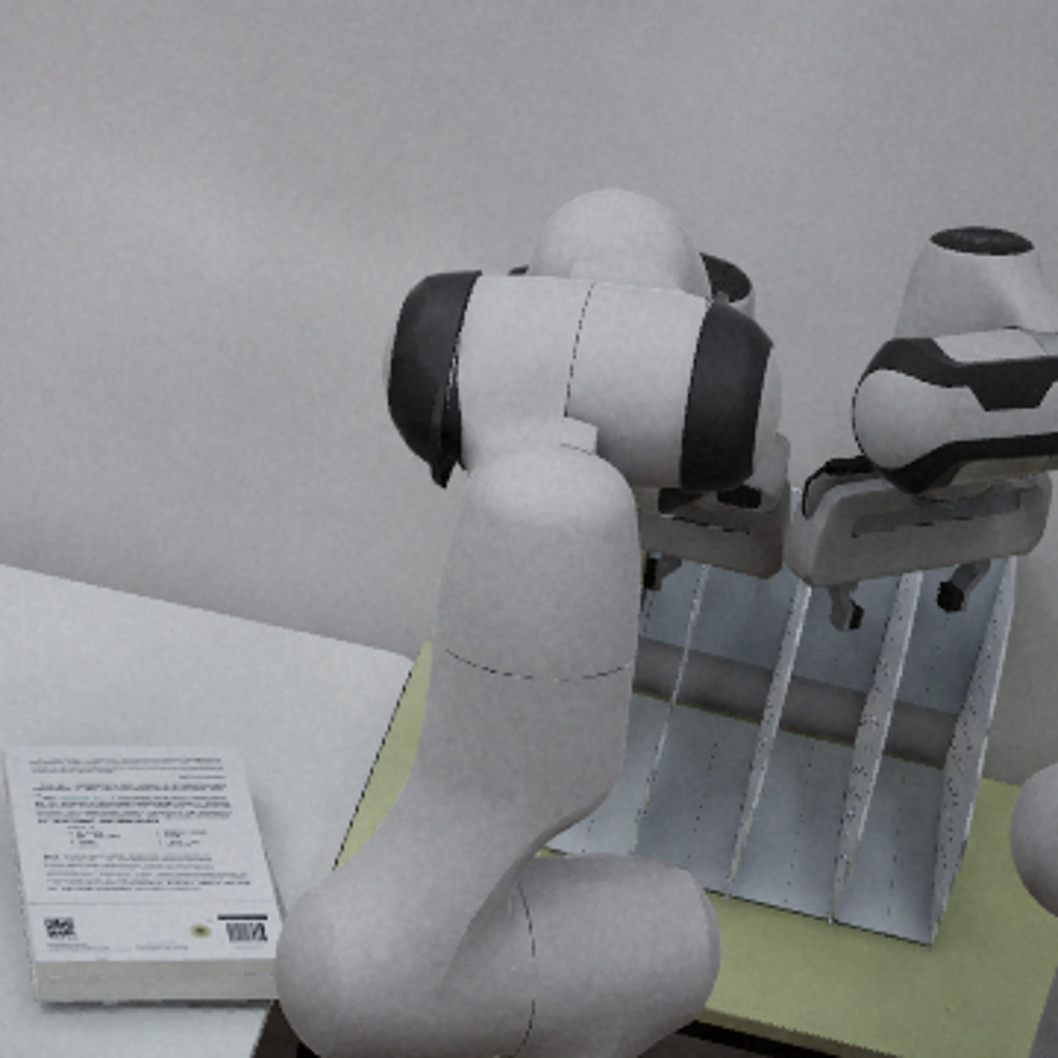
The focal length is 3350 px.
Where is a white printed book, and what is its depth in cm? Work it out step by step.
Location: (142, 897)
Edge pixels: (15, 862), (264, 859)
Size in the image = sqrt((264 - 15)**2 + (862 - 859)**2) = 249 px
Actual size ~ 18.7 cm
Distance from the camera = focal length * actual size / size in the image = 3350 * 18.7 / 249 = 251.6 cm
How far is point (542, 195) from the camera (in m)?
2.665
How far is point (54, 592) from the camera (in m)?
2.888
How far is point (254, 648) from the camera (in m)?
2.863
